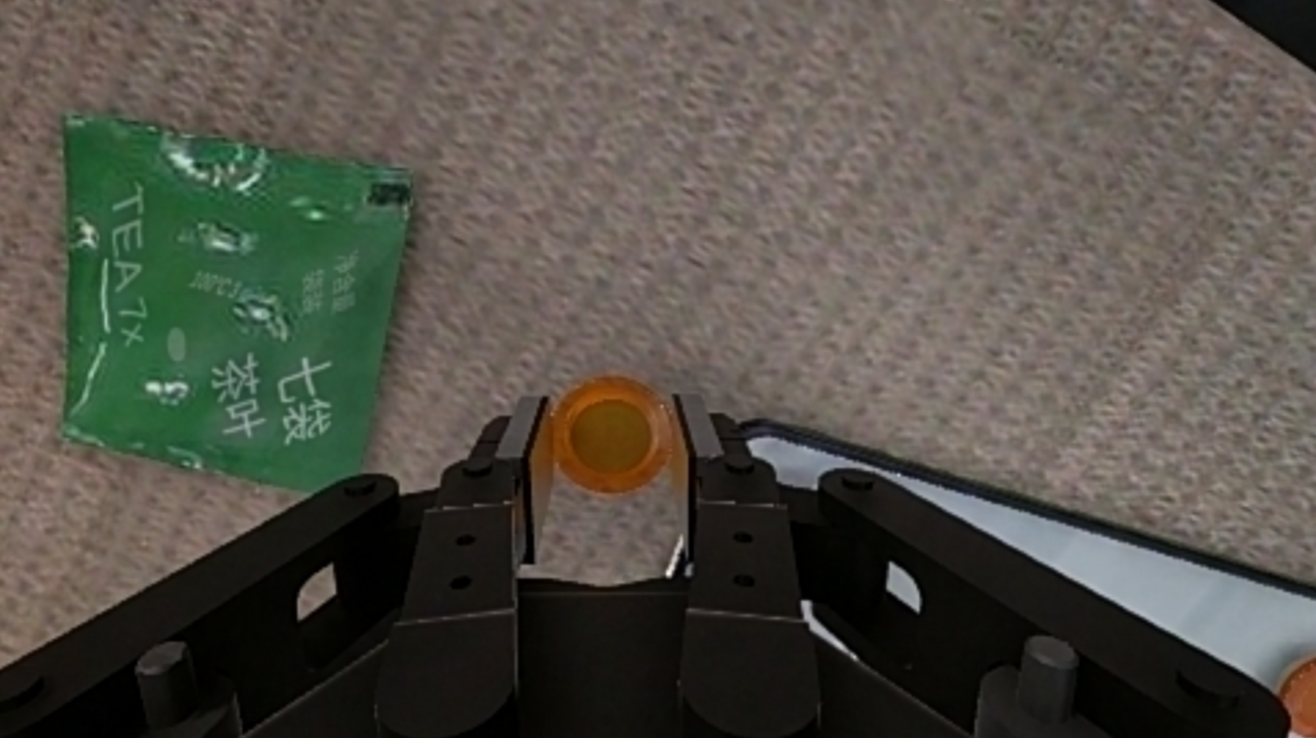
Input: How broad is the green packet (cm)? No need to be exact. Leave out the unit.
Output: 9
